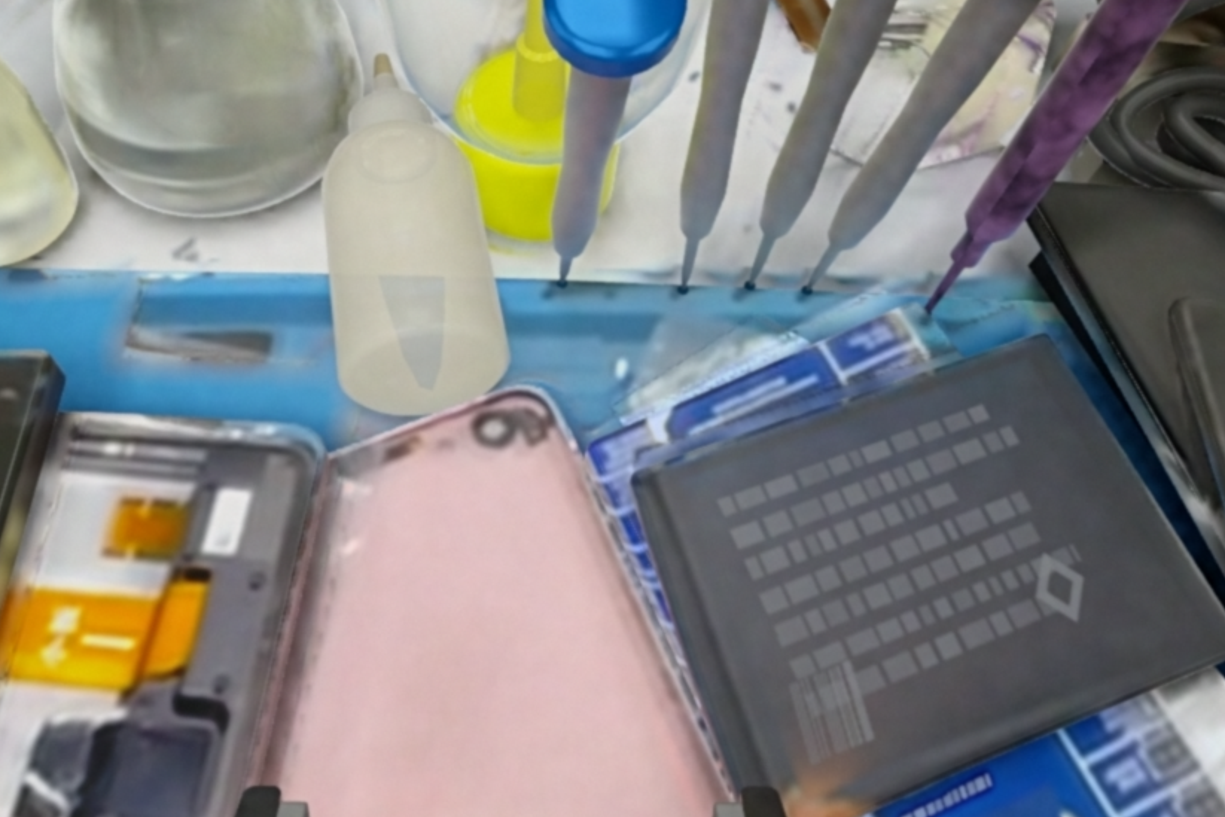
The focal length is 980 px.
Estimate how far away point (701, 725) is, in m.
0.18
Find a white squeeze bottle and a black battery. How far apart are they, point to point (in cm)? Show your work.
White squeeze bottle: pixel (438, 252), depth ≈ 20.4 cm
Black battery: pixel (813, 554), depth ≈ 18.2 cm
Offset across the image ≈ 9.2 cm
Depth offset = 20.4 − 18.2 = 2.2 cm
Total distance = √(offset across the image² + depth offset²) = √(9.2² + 2.2²) = 9.5 cm
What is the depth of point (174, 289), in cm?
23.8
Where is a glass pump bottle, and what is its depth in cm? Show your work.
Location: (252, 101)
Edges: (64, 108), (354, 43)
Size in the image = √((354 − 64)² + (108 − 43)²) = 297 px
Actual size ≈ 7.0 cm
Distance from the camera = focal length × actual size / size in the image = 980 × 7.0 / 297 = 23.1 cm
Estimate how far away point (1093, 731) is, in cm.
17.2
